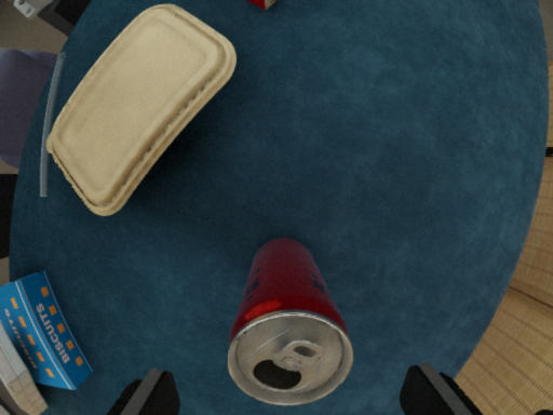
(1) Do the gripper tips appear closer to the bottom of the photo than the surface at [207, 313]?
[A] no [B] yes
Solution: [B] yes
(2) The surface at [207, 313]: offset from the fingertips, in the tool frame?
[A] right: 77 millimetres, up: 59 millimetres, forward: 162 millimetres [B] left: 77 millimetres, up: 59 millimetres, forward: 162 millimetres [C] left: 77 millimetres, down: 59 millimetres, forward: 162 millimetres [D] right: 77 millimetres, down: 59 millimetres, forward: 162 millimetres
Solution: [C] left: 77 millimetres, down: 59 millimetres, forward: 162 millimetres
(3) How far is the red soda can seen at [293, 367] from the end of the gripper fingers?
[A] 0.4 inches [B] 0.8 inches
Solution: [B] 0.8 inches
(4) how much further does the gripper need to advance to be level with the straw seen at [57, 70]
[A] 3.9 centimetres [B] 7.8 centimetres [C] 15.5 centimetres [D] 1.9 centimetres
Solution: [C] 15.5 centimetres
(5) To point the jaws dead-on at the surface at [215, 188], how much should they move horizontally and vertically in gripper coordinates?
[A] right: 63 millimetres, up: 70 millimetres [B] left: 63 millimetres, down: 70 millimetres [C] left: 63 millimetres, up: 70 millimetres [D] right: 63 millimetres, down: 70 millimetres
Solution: [C] left: 63 millimetres, up: 70 millimetres
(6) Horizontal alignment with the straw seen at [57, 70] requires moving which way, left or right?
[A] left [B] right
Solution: [A] left
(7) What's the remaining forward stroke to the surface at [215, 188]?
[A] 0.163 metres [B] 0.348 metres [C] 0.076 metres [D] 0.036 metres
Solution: [A] 0.163 metres
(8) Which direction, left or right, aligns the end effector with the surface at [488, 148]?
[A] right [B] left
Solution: [A] right
